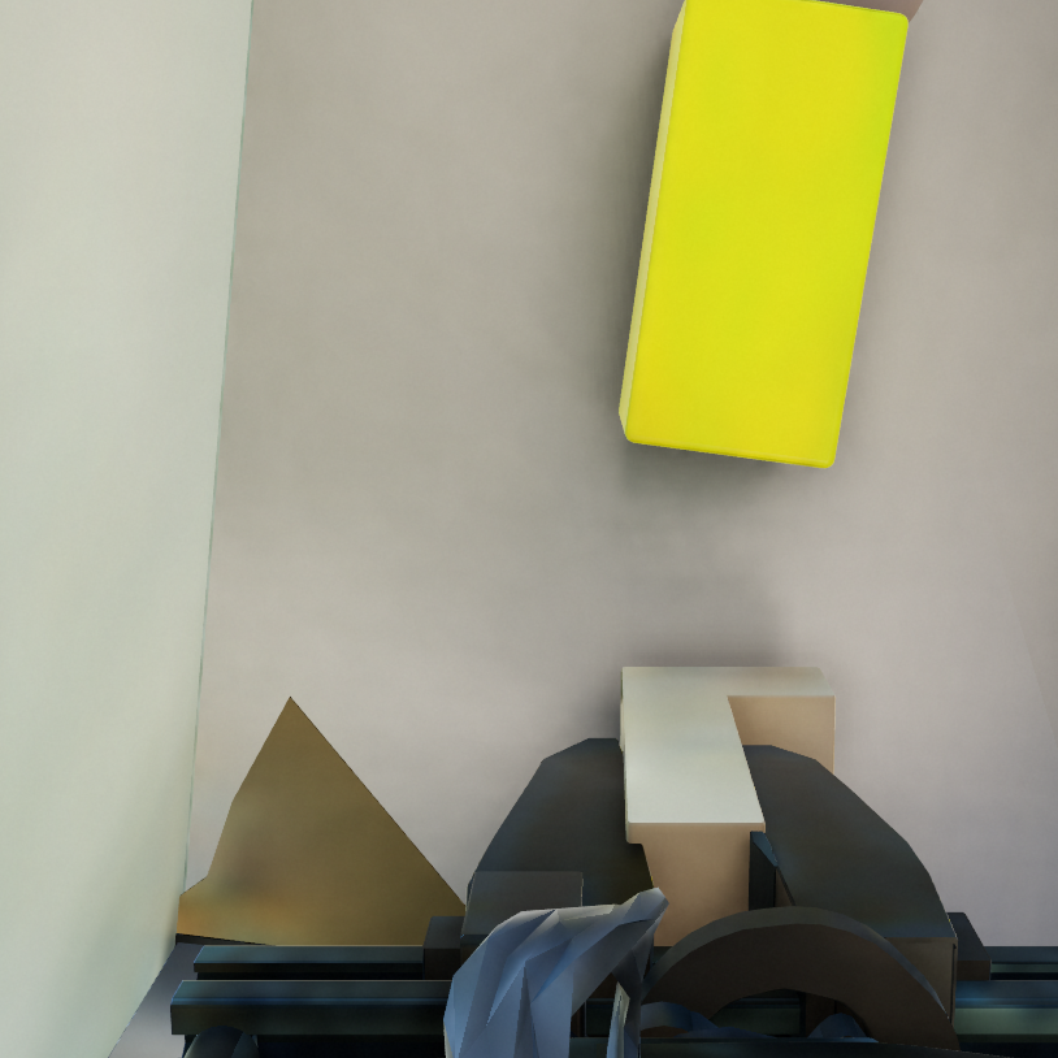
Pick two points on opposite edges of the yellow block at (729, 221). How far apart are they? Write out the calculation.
True size ~ 3.0 cm
Edge pixels: (647, 209), (870, 243)
Apparent size = sqrt((870 - 647)**2 + (243 - 209)**2) = 226 px
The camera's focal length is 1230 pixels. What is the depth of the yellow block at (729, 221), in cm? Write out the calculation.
Depth = focal length * true size / apparent size = 1230 * 3.0 / 226 = 16.3 cm
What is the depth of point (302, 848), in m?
0.203
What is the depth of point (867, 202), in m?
0.161
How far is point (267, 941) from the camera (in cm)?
20.5
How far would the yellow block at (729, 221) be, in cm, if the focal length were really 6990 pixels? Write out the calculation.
Depth = focal length * true size / apparent size = 6990 * 3.0 / 226 = 92.8 cm
